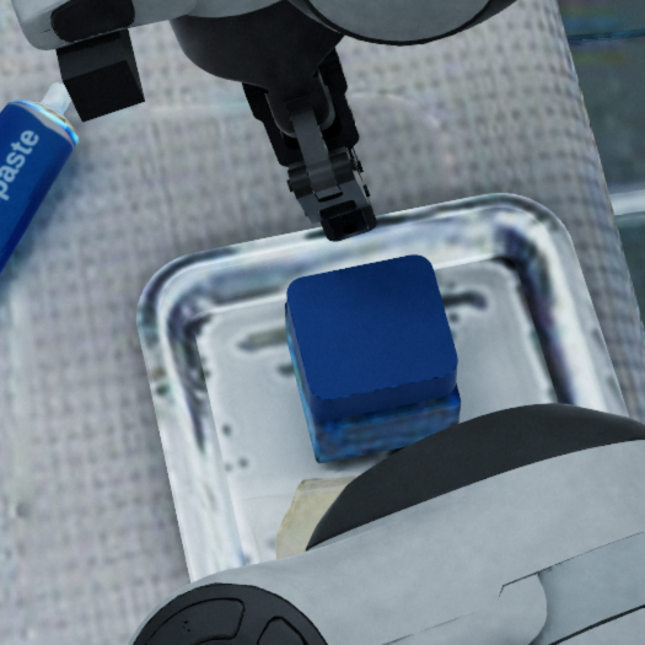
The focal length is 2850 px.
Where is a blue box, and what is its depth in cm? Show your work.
Position in the image: (363, 388)
Edges: (354, 266), (393, 449)
Size in the image = sqrt((393 - 354)^2 + (449 - 266)^2) = 187 px
True size: about 7.9 cm
Depth = focal length * true size / size in the image = 2850 * 7.9 / 187 = 120.4 cm
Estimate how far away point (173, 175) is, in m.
1.265
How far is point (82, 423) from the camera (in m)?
1.210
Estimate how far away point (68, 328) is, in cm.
123.1
